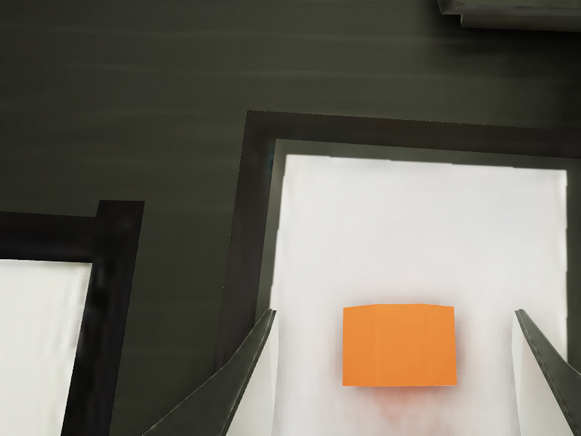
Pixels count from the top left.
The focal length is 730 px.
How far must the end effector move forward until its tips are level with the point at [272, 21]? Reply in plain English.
About 65 mm along the axis.
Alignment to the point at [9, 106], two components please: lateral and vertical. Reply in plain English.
Translate 122 mm left and 51 mm up.
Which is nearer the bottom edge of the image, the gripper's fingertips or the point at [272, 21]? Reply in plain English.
The gripper's fingertips are nearer the bottom of the image than the point at [272, 21].
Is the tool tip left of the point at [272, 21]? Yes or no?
no
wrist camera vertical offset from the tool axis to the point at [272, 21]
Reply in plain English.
Looks like 77 mm up.
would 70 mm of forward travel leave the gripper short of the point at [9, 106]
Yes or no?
no
